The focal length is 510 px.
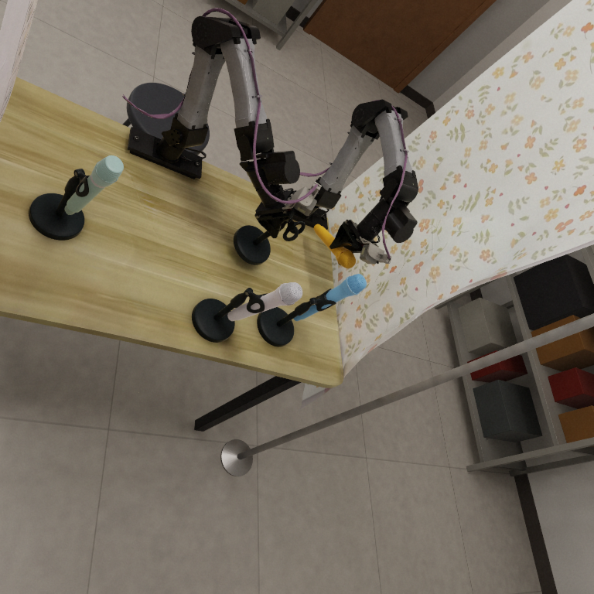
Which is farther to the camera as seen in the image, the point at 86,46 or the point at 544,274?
the point at 544,274

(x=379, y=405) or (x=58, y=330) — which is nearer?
(x=379, y=405)

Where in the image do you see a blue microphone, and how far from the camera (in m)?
(349, 286), 1.232 m

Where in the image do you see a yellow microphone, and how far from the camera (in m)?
[346,261], 1.385 m

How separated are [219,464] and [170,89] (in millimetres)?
1442

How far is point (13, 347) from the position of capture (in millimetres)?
1681

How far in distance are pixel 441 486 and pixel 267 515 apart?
107.5cm

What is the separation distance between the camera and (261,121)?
117.2 cm

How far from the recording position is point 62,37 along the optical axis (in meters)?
2.36

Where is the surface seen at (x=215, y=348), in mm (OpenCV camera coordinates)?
(-200, 126, 1257)

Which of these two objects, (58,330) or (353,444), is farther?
(353,444)

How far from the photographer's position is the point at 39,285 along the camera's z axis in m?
1.06

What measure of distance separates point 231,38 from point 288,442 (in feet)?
5.24

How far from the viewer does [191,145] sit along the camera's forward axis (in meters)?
1.33

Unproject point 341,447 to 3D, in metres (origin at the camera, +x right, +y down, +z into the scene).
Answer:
(0.202, 0.684, 2.332)

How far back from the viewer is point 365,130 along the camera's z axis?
1416mm

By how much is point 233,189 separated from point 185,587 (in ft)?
4.26

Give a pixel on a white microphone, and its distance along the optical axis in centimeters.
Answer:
(285, 295), 108.4 centimeters

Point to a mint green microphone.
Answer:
(108, 171)

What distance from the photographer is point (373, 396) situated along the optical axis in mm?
2599

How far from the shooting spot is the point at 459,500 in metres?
2.65
